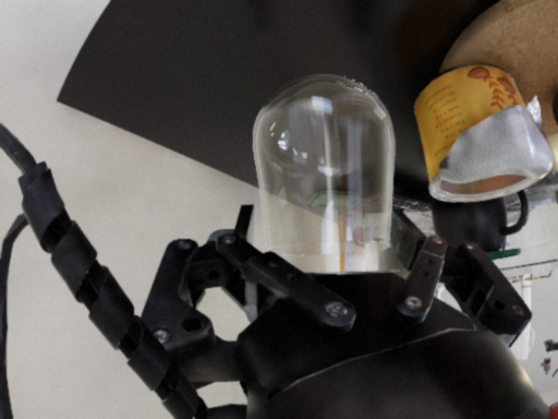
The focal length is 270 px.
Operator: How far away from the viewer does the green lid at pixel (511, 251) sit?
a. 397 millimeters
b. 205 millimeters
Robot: b.
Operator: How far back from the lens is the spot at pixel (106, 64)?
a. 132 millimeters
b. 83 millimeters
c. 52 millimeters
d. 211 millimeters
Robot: a.
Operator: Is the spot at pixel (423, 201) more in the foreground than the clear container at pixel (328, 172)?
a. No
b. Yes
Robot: a.
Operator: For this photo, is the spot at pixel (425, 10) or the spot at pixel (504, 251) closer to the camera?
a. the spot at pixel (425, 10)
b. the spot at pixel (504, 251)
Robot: a.
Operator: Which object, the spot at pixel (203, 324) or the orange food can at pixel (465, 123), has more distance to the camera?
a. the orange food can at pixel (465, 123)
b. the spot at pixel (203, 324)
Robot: a.
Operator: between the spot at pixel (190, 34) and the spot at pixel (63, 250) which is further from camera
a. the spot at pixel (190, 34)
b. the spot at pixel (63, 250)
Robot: a.
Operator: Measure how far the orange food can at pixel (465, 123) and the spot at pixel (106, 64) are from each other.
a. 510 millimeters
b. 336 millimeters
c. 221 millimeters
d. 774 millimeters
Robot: c.
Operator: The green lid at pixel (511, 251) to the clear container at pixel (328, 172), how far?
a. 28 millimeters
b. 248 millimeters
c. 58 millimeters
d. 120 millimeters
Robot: b.
